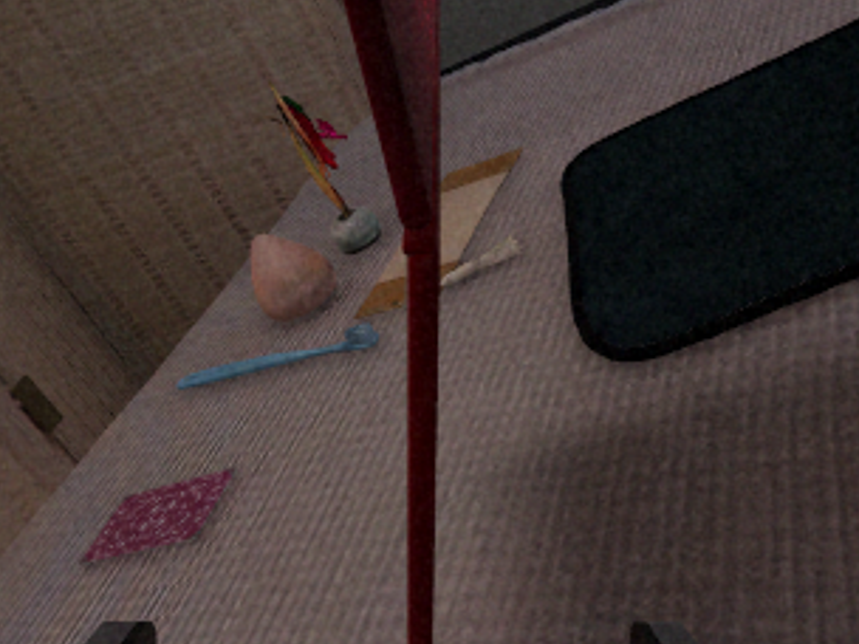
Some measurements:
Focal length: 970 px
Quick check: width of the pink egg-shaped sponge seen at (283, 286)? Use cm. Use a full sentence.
The true width of the pink egg-shaped sponge seen at (283, 286) is 6.2 cm.
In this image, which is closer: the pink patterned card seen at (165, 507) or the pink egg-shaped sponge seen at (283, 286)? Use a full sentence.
Of the pink patterned card seen at (165, 507) and the pink egg-shaped sponge seen at (283, 286), the camera is closer to the pink patterned card.
